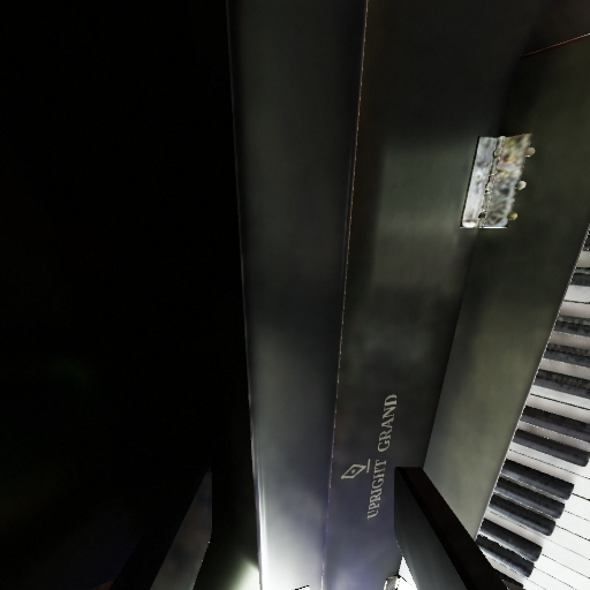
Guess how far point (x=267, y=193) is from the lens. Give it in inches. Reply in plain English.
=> The photo places point (x=267, y=193) at a depth of 1.8 inches.
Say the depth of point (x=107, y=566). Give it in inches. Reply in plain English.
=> The camera sees point (x=107, y=566) at a depth of 3.4 inches.
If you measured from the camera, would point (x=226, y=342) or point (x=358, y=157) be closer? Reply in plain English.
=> Point (x=226, y=342) and point (x=358, y=157) differ in depth, and the closer of them is point (x=358, y=157).
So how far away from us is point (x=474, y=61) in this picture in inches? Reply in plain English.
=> Point (x=474, y=61) has a depth from the camera of 3.9 inches.
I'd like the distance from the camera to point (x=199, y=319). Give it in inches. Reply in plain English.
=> The estimated depth of point (x=199, y=319) from the camera is 4.3 inches.
